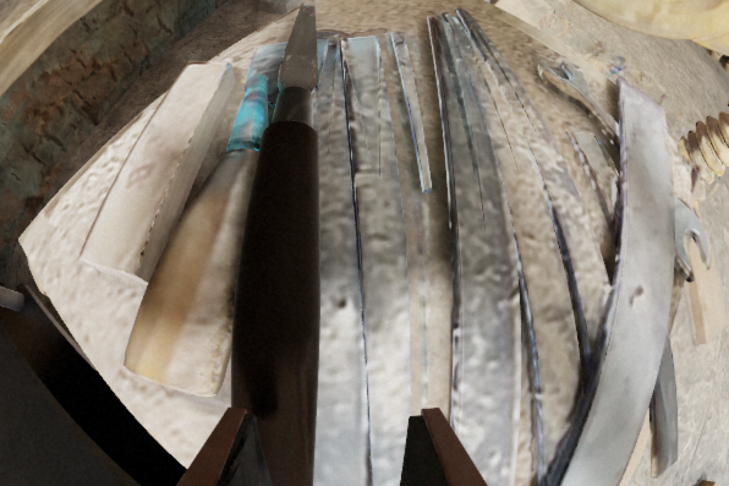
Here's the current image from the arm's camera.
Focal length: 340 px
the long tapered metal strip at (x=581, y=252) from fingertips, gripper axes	12.9 cm to the right / 3.5 cm up / 8.3 cm forward
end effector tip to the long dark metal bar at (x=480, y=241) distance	11.1 cm
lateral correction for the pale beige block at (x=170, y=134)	Left
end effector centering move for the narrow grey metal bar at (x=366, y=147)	1.5 cm to the right / 8.5 cm up
